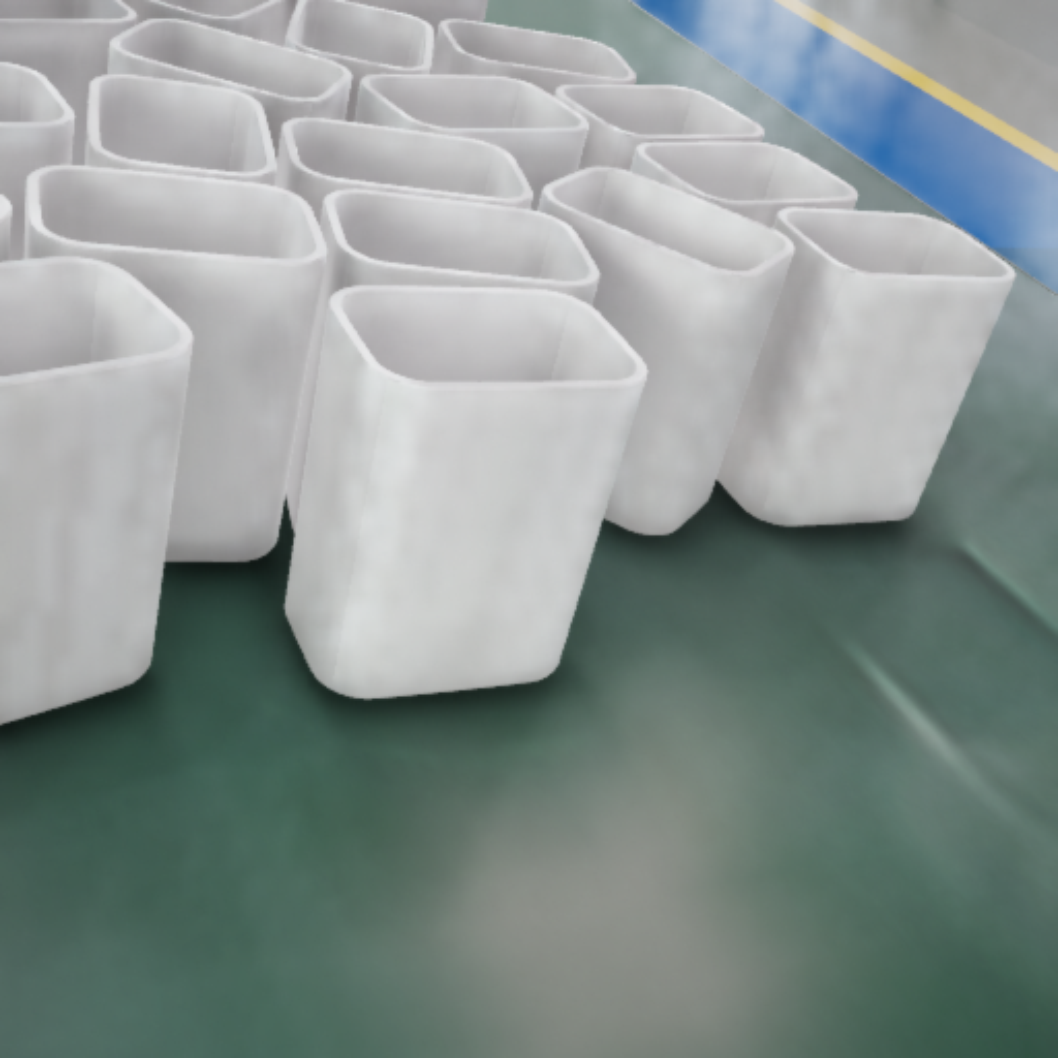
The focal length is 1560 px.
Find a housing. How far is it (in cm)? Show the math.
Position in the image: (434, 509)
Edge pixels: (436, 692), (494, 287)
Apparent size = sqrt((494 - 436)^2 + (692 - 287)^2) = 409 px
True size: about 6.1 cm
Depth = focal length * true size / apparent size = 1560 * 6.1 / 409 = 23.3 cm
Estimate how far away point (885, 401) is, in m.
0.291
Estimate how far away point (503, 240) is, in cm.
26.4
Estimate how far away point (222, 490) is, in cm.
24.4
